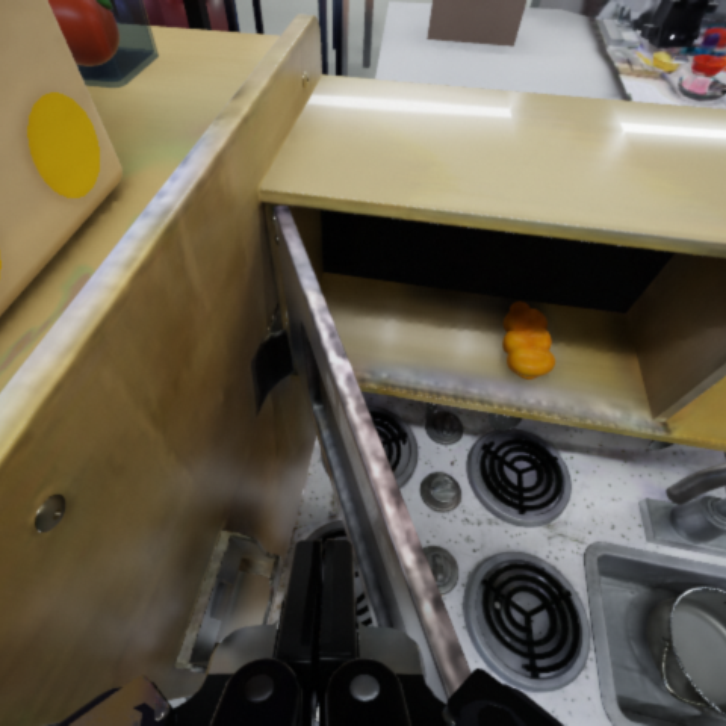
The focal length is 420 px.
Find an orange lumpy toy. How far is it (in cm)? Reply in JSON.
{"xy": [519, 325], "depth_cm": 37.3}
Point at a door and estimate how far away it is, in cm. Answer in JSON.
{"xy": [375, 498], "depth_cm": 14.5}
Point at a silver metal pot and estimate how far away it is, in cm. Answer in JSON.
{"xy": [710, 655], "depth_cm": 50.8}
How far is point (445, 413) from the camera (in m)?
0.602
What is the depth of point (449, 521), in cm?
53.4
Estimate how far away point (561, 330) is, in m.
0.400
